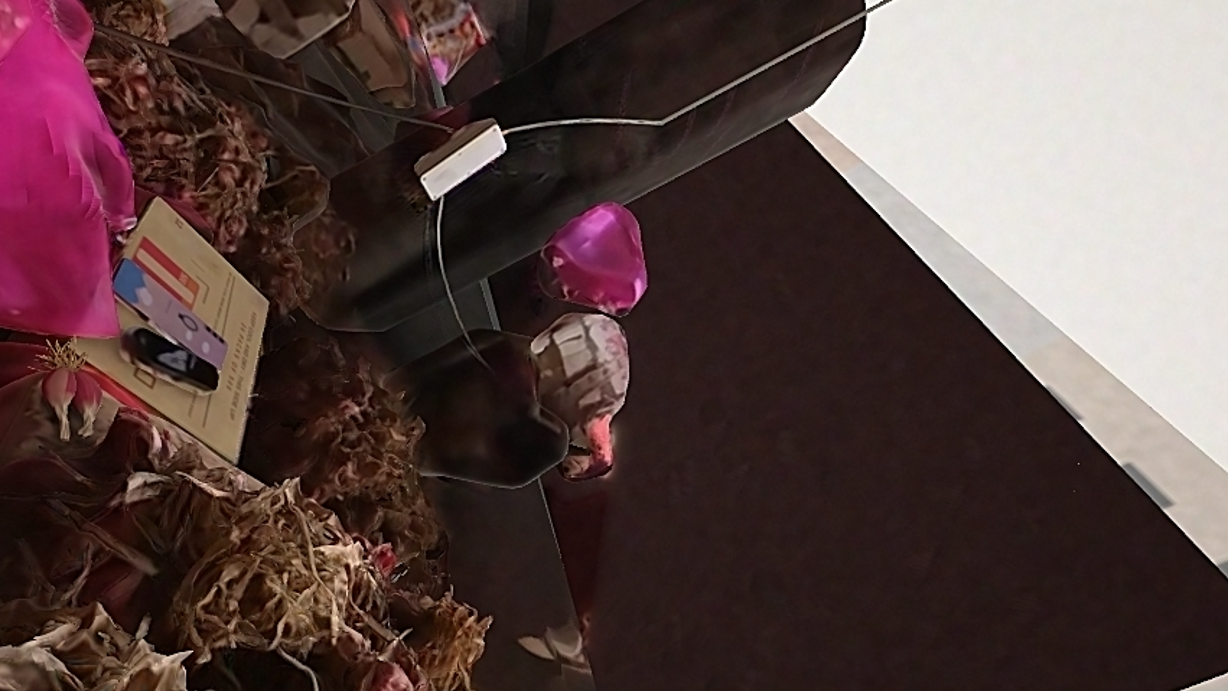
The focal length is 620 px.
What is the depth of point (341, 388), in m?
1.083
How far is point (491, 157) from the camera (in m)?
1.233
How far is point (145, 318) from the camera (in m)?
0.777
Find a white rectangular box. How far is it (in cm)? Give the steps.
Position in the image: (468, 146)
Edge pixels: (419, 184), (499, 128)
Size in the image = sqrt((499 - 419)**2 + (184 - 128)**2) = 98 px
Real size ~ 18.6 cm
Depth = focal length * real size / size in the image = 620 * 18.6 / 98 = 117.7 cm
